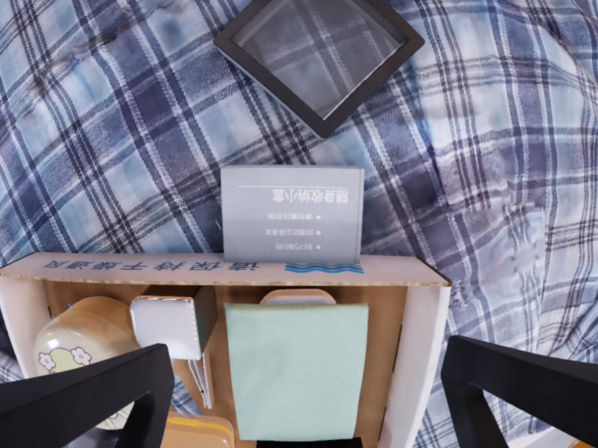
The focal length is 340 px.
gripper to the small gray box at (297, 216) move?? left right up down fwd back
left by 3 mm / up by 24 mm / forward by 77 mm
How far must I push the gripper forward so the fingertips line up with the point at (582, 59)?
98 mm
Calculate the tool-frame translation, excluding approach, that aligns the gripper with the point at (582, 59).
right by 184 mm / up by 133 mm
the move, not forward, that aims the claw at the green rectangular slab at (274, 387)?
left by 16 mm / down by 69 mm
